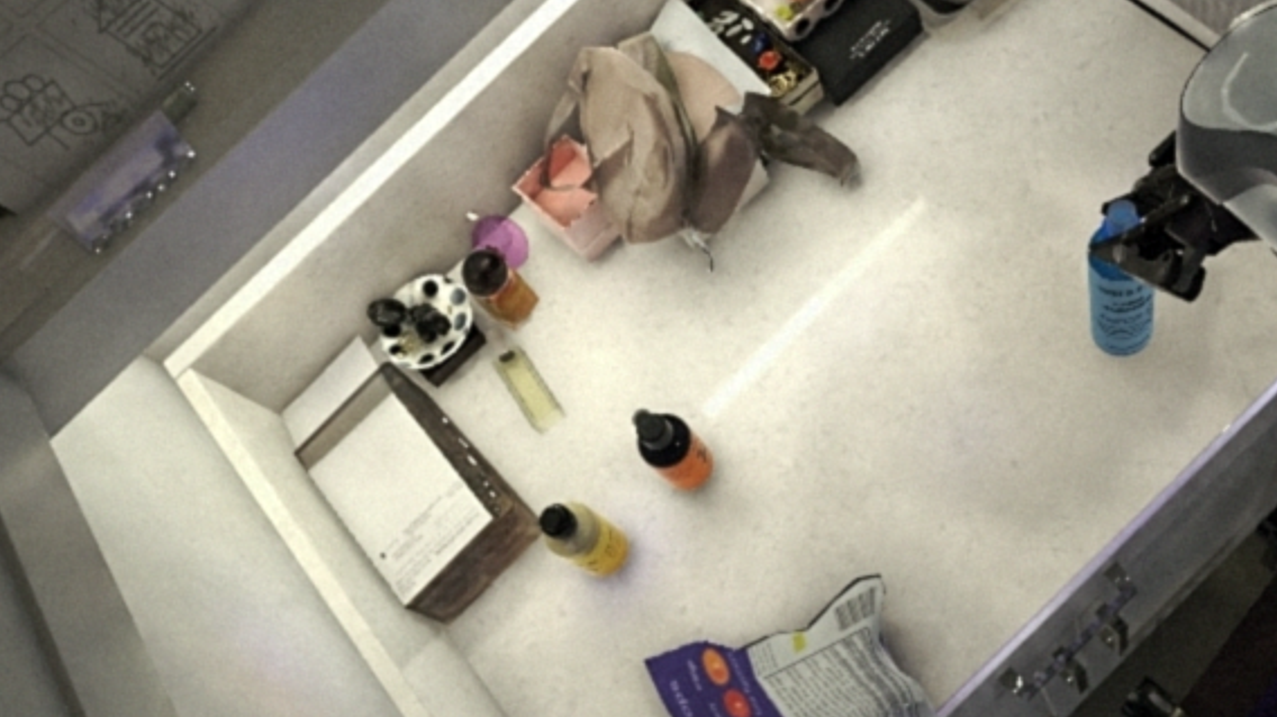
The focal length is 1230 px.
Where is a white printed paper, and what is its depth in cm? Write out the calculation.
Pixel: (363, 486)
Edge pixels: (353, 535), (447, 460)
Span in pixels = √((447 - 353)² + (535 - 460)²) = 120 px
Real span ≈ 10.6 cm
Distance from the camera = focal length · real span / span in pixels = 1230 · 10.6 / 120 = 108.7 cm
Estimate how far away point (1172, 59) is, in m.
1.07
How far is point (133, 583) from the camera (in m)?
0.72
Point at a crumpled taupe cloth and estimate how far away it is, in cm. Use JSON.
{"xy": [650, 165], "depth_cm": 99.8}
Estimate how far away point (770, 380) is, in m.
1.07
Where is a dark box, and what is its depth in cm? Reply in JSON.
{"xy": [365, 396], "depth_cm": 111.1}
